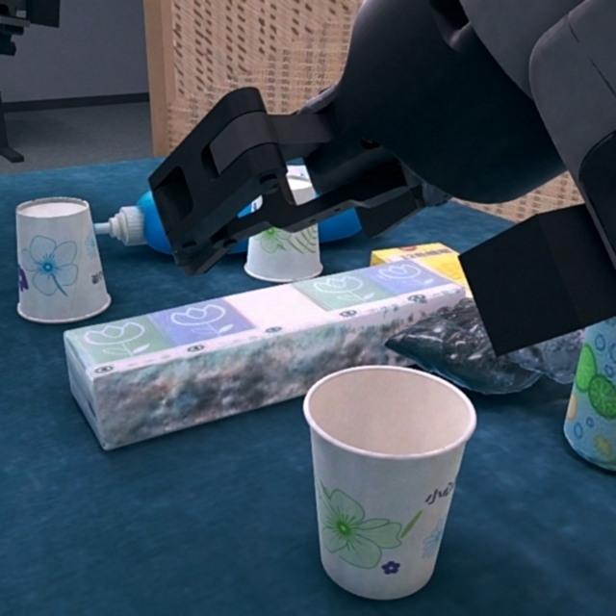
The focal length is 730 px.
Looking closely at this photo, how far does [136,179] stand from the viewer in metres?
0.955

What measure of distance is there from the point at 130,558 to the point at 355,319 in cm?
20.9

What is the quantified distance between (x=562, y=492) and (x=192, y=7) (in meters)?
0.900

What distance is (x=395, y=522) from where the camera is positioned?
0.958 ft

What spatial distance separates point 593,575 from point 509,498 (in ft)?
0.193

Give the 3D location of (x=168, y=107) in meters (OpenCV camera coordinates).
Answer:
(-0.206, -0.298, 1.078)

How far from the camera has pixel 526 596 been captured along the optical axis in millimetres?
319

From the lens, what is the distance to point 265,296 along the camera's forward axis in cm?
49.8

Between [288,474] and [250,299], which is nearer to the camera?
[288,474]

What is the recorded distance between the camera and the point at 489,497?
0.380 m

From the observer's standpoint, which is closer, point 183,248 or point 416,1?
point 416,1

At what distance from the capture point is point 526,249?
0.152 m

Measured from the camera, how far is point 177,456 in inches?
16.00

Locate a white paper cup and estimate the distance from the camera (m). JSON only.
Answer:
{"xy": [73, 259], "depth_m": 0.547}

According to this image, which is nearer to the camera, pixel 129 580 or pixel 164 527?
pixel 129 580

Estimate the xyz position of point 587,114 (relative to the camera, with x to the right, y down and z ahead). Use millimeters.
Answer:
(56, -39, 144)

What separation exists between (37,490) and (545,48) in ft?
1.094

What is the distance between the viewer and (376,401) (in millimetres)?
342
